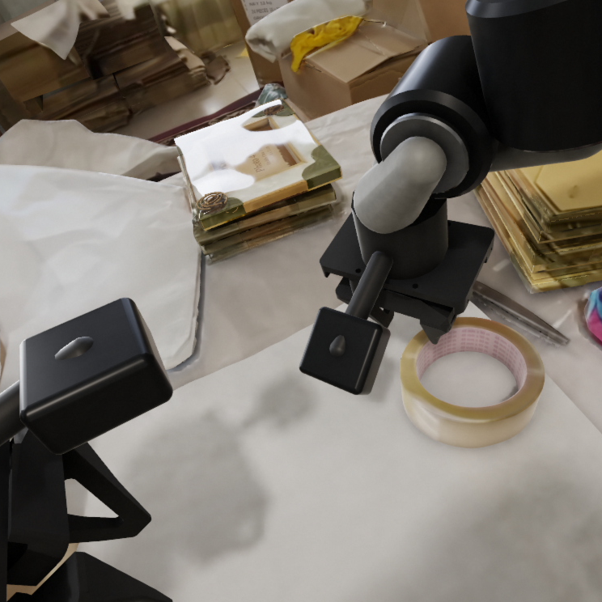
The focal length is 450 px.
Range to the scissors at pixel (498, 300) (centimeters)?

46.3 centimeters

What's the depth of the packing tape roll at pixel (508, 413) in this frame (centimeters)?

33.8 centimeters

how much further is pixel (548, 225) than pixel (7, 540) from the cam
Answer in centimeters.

25.5 centimeters

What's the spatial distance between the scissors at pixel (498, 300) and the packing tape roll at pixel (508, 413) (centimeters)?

15.8 centimeters

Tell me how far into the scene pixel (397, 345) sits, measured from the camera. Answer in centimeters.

45.1 centimeters

